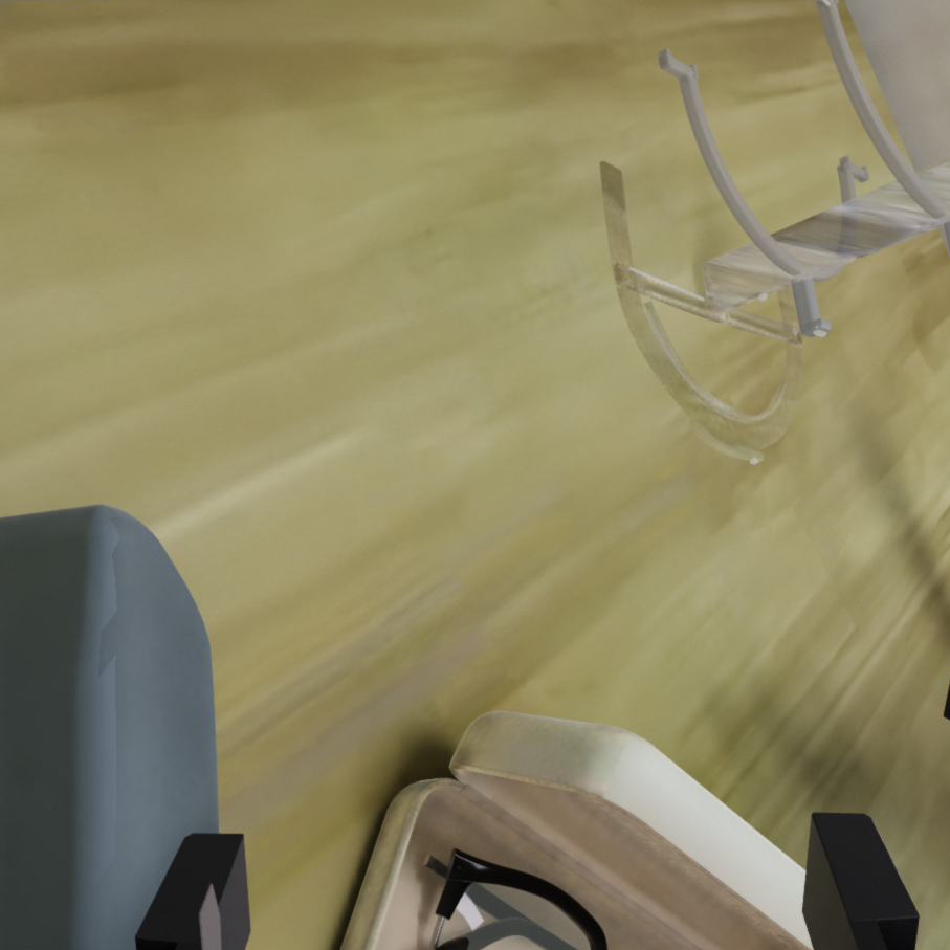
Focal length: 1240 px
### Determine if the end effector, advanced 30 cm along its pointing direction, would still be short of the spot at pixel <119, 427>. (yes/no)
no

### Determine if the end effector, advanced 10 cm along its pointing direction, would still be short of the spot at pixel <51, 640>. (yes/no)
no

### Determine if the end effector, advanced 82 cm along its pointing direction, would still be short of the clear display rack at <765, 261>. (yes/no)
no

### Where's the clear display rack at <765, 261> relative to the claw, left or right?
Right for the clear display rack at <765, 261>.

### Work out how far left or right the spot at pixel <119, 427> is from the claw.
My estimate is 3.9 in left.

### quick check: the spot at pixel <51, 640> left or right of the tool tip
For the spot at pixel <51, 640>, it's left.

